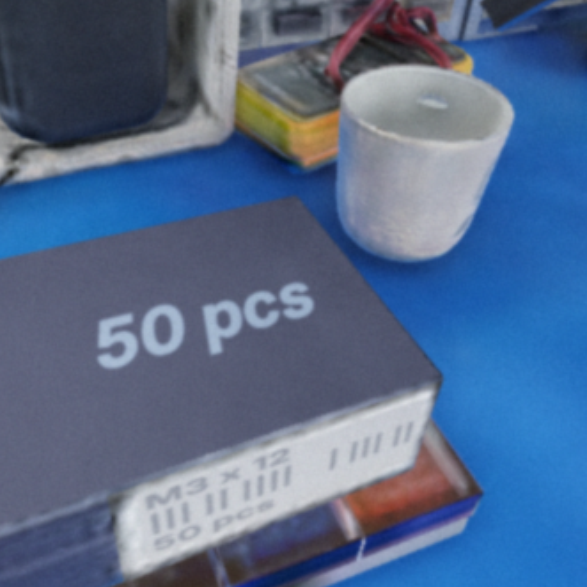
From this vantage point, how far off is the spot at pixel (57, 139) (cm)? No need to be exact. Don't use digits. Forty centimetres.
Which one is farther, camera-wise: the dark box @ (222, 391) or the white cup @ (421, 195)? The white cup.
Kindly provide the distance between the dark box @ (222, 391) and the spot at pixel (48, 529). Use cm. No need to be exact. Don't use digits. Six centimetres.
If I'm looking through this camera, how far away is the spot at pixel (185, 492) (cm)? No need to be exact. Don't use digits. Nineteen centimetres.
